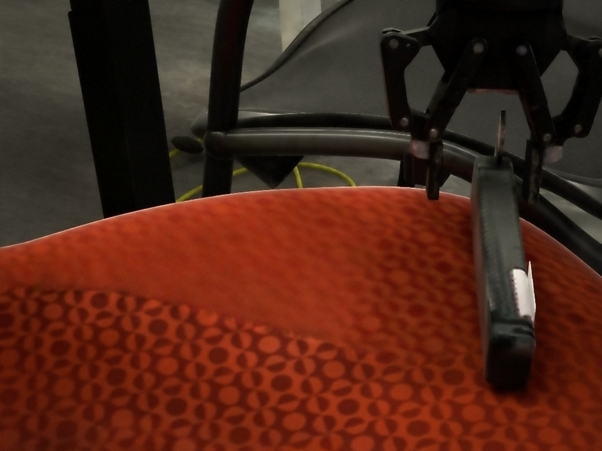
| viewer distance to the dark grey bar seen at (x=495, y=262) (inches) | 24.0 |
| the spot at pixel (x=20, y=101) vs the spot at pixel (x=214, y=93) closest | spot at pixel (x=214, y=93) |
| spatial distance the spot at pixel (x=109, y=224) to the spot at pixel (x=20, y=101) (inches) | 61.7 |
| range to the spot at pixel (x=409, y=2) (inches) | 47.2 |
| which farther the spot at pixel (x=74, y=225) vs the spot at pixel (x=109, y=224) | spot at pixel (x=74, y=225) |
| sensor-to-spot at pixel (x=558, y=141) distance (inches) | 25.8 |
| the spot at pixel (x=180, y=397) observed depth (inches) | 23.9 |
